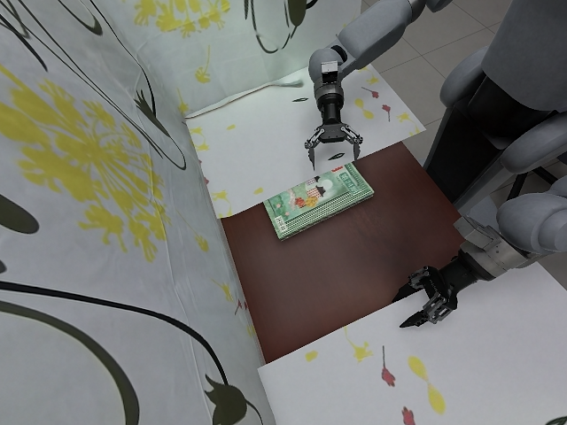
Q: Could you estimate how far the point at 422,343 is from the camera? Give it in metres. Roughly is fine. Leave out the unit.
A: 0.46
Q: Could you estimate how far the point at 501,97 is from the camera? Give it in metres. Roughly is fine. Leave out the unit.
A: 0.41
Q: Could you estimate how far the point at 513,219 is from the camera? Give it in metres. Roughly is fine. Leave out the unit.
A: 0.33
Q: Could you estimate how far the point at 198,105 is from the camera? Give it in metres. Roughly is fine. Leave out the unit.
A: 0.79
Q: Could you estimate how far the point at 232,289 is from the camera? Give it in metres. Roughly is fine. Leave out the unit.
A: 0.54
Q: Could you estimate how far the point at 531,324 is from the camera? Give it in metres. Roughly is fine. Leave out the unit.
A: 0.43
Q: How much distance lies between the point at 513,219 and the point at 501,97, point to point? Give it in metres. Roughly is fine. Leave out the unit.
A: 0.26
Q: Depth reading at the point at 8,392? Give it in metres. Roughly is fine. Leave out the unit.
A: 0.15
